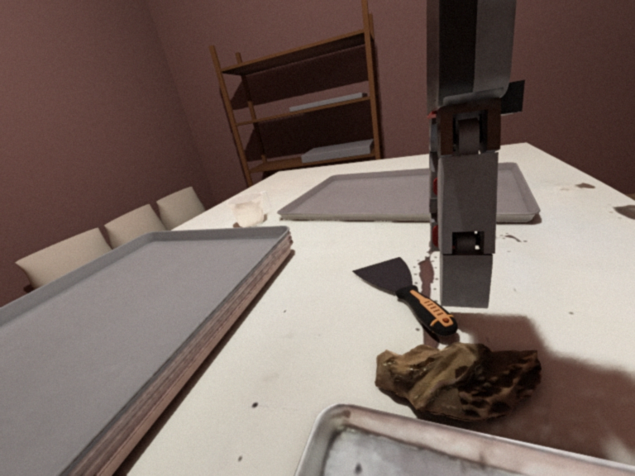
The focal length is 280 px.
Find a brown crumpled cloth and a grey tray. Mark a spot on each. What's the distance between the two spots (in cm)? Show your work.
Brown crumpled cloth: pixel (456, 394), depth ≈ 25.4 cm
Grey tray: pixel (370, 203), depth ≈ 85.2 cm
Offset across the image ≈ 25.2 cm
Depth offset = 85.2 − 25.4 = 59.8 cm
Distance = √(offset across the image² + depth offset²) = √(25.2² + 59.8²) = 64.9 cm
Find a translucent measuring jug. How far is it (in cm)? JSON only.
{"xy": [245, 207], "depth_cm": 82.5}
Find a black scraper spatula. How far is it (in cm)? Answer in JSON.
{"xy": [384, 278], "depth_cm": 47.6}
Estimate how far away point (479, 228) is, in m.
0.202
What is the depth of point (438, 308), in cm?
35.8
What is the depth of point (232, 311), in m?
0.427
